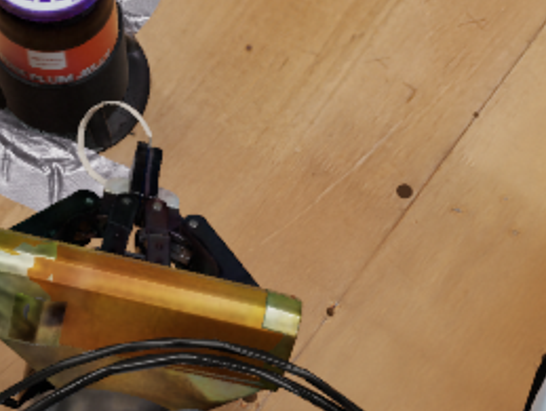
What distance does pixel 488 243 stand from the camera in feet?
3.134

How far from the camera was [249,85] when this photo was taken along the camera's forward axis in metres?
0.990

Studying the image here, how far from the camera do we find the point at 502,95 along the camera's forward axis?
99.6 cm

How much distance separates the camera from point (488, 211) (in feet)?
3.162

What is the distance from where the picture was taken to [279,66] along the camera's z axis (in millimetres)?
996

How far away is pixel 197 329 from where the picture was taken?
0.617 m

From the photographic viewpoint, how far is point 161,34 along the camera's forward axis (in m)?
1.001

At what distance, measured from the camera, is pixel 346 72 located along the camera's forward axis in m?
0.997

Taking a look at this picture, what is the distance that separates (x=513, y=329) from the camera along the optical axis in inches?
36.76
